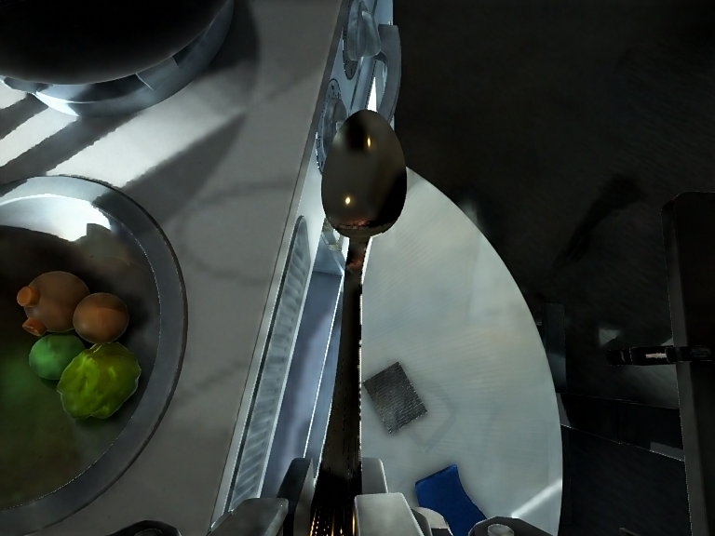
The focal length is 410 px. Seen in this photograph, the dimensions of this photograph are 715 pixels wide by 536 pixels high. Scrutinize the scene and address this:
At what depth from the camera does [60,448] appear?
221 mm

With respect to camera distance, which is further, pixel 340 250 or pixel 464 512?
pixel 464 512

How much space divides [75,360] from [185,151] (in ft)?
0.427

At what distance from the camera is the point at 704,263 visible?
46.3 centimetres

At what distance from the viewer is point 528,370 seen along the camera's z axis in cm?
59.0

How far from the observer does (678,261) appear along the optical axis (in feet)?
1.535

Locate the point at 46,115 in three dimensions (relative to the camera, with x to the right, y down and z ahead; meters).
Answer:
(-0.168, -0.082, 0.223)

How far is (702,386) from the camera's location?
43.4 centimetres

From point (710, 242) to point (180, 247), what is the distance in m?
0.556

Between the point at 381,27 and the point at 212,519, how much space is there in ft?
1.206

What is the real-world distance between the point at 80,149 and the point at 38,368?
0.401 feet

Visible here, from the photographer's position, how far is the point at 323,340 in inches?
17.45

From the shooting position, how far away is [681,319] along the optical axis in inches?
17.95

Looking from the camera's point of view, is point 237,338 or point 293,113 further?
point 293,113

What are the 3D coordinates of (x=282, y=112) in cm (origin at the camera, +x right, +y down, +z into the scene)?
(-3.8, -7.9, 21.0)

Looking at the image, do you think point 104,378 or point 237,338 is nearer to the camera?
point 237,338

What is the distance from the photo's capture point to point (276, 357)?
231 millimetres
